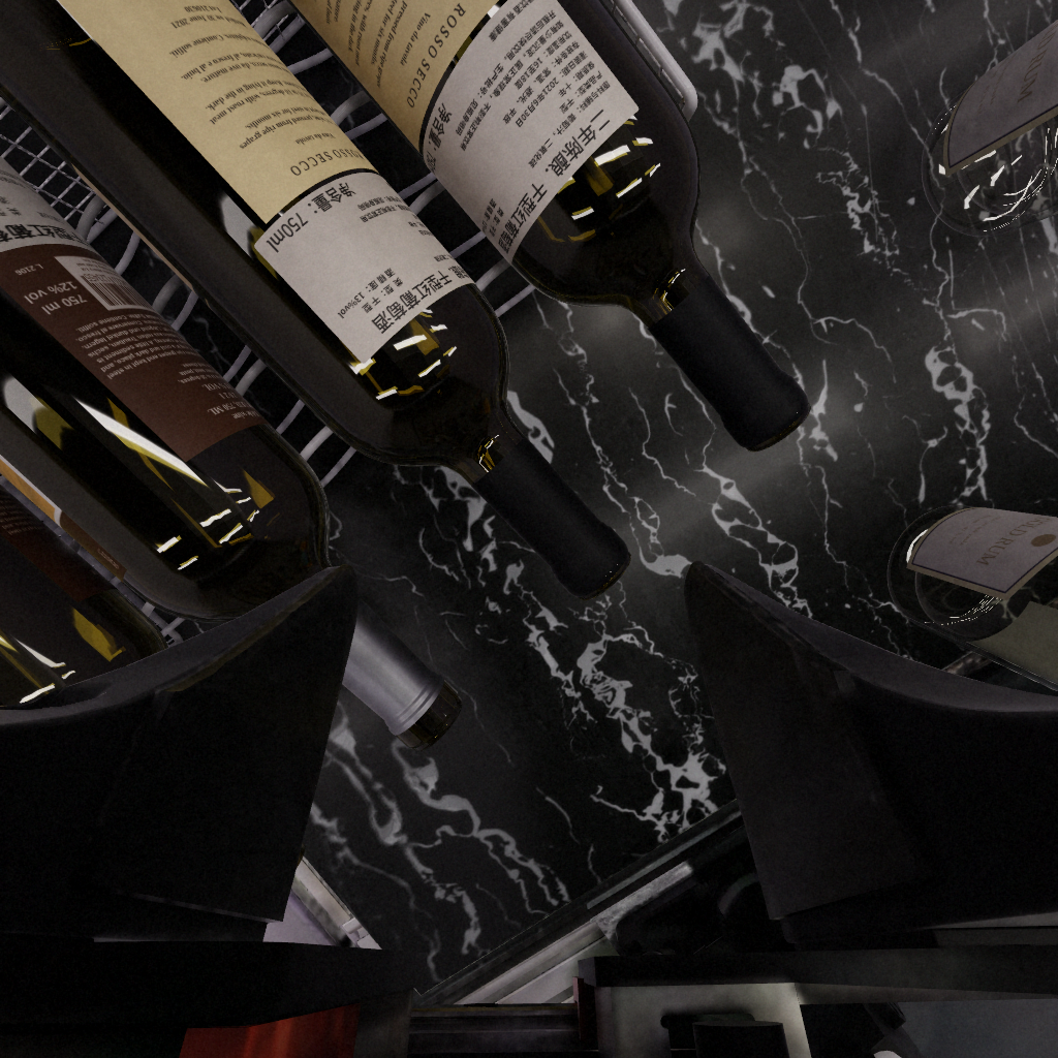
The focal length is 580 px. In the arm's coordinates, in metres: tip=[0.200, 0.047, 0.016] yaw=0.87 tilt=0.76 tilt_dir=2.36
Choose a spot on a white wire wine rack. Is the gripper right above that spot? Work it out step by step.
White wire wine rack: pixel (676, 74)
Going straight down, the gripper lands at: (506, 515)
Gap right in the image ≈ 0.062 m
Gap up in the image ≈ 0.151 m
Image right, in the arm's axes = (cos(yaw), sin(yaw)) = (cos(0.87), sin(0.87)) = (0.645, 0.764)
Image up, in the arm's axes = (-sin(yaw), cos(yaw)) = (-0.764, 0.645)
Move = gap right × image right + gap up × image up = 0.062 × (0.645, 0.764) + 0.151 × (-0.764, 0.645) = (-0.075, 0.145) m
New position = tip + move = (0.200, 0.047) + (-0.075, 0.145) = (0.125, 0.192) m
Distance to move = √((-0.075)² + 0.145²) = 0.163 m
Lined up (within 0.02 m)? 0.163 ≥ 0.02, so no
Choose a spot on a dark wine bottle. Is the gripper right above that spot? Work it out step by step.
Dark wine bottle: pixel (551, 137)
Going straight down, the gripper lands at: (506, 515)
Gap right in the image ≈ 0.016 m
Gap up in the image ≈ 0.117 m
Image right, in the arm's axes = (cos(yaw), sin(yaw)) = (cos(0.87), sin(0.87)) = (0.645, 0.764)
Image up, in the arm's axes = (-sin(yaw), cos(yaw)) = (-0.764, 0.645)
Move = gap right × image right + gap up × image up = 0.016 × (0.645, 0.764) + 0.117 × (-0.764, 0.645) = (-0.079, 0.088) m
New position = tip + move = (0.200, 0.047) + (-0.079, 0.088) = (0.121, 0.135) m
Distance to move = √((-0.079)² + 0.088²) = 0.118 m
Lined up (within 0.02 m)? 0.118 ≥ 0.02, so no
